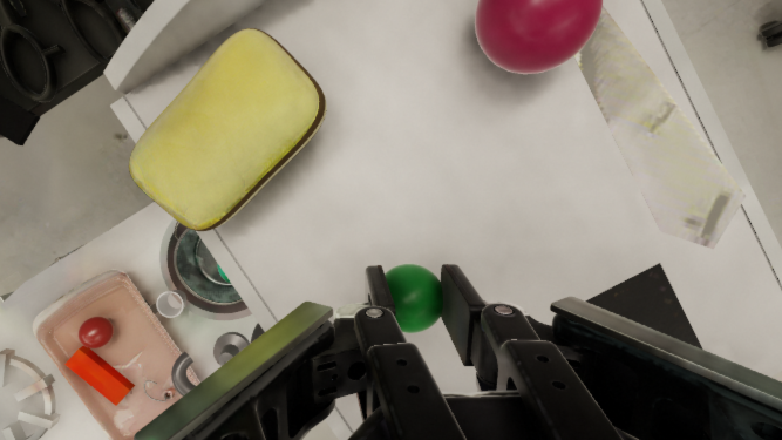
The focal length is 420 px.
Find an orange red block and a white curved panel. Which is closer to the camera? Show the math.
Orange red block: at (99, 372), depth ≈ 55.6 cm
White curved panel: at (138, 60), depth ≈ 18.9 cm
Depths: 18.9 < 55.6
Closer: white curved panel
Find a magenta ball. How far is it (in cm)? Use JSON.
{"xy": [553, 29], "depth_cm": 16.4}
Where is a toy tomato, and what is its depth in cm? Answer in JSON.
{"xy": [100, 326], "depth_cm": 53.4}
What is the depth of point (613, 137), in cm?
21.3
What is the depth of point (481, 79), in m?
0.210
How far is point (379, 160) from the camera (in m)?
0.213
